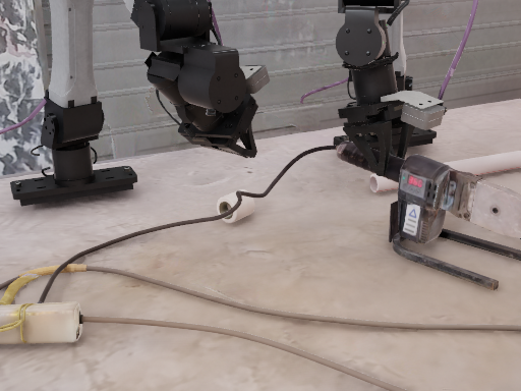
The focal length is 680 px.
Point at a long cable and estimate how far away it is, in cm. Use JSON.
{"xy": [388, 325], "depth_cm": 74.7}
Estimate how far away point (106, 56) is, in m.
1.549
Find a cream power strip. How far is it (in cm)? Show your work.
Position in the image: (41, 323)
Opposite edges: (41, 303), (42, 342)
Span in the image = sqrt((42 - 41)**2 + (342 - 303)**2) = 39 px
True span ~ 4.2 cm
Distance from the camera = focal length * true span / span in the image = 680 * 4.2 / 39 = 73.2 cm
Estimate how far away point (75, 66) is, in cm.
101.6
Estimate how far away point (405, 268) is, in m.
0.888
